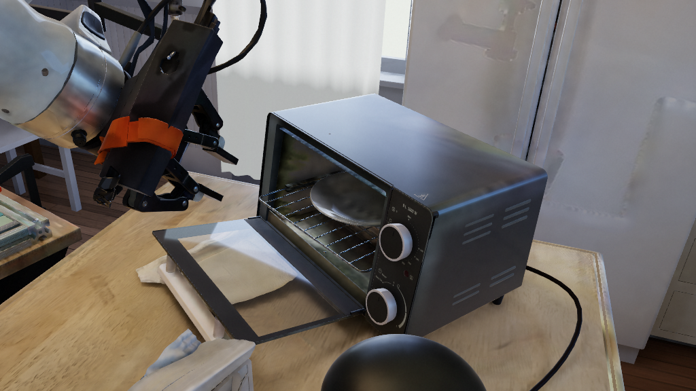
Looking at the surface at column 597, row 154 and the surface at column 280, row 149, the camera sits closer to the surface at column 280, row 149.
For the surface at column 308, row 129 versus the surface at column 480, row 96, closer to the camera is the surface at column 308, row 129.
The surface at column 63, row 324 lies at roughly 71.4 cm from the camera.
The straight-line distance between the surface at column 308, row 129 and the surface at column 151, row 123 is 38.7 cm.
